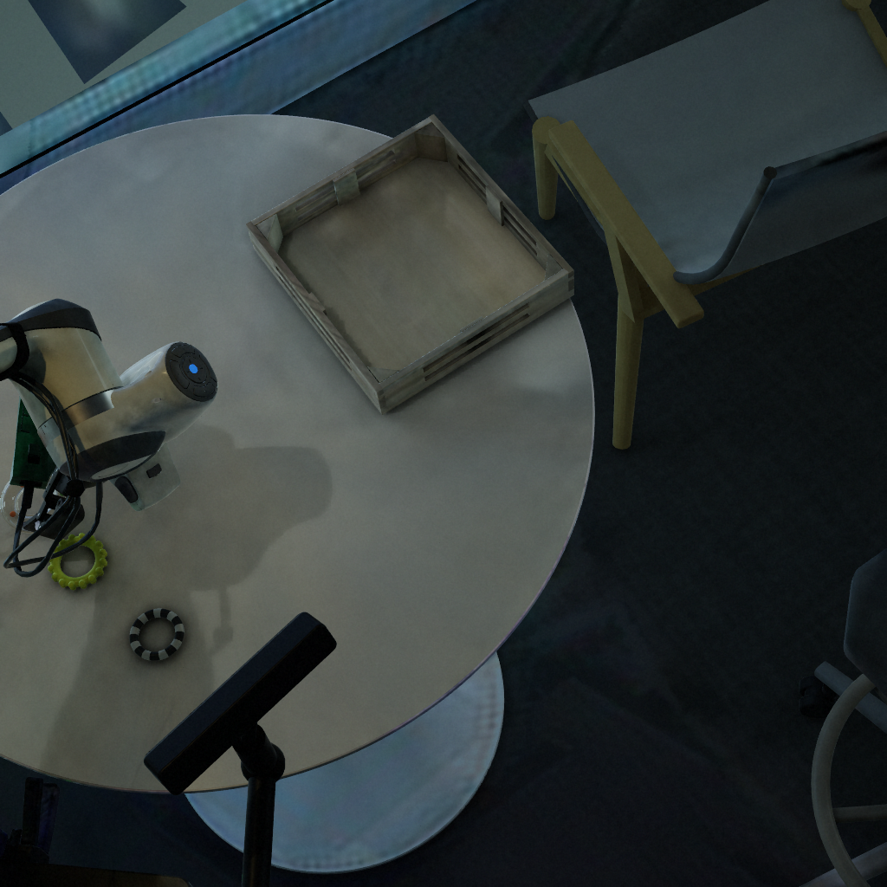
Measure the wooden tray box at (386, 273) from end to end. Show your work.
Actual size ~ 28.8 cm
Edges: (310, 322), (508, 197)
Size in the image = sqrt((508 - 310)**2 + (322 - 197)**2) = 234 px
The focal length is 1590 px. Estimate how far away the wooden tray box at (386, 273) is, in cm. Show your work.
Depth = focal length * actual size / size in the image = 1590 * 28.8 / 234 = 195.7 cm
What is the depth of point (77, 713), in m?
1.722
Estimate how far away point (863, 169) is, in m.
2.114
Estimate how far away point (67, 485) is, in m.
1.496
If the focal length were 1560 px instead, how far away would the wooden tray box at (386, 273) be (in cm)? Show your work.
Depth = focal length * actual size / size in the image = 1560 * 28.8 / 234 = 192.0 cm
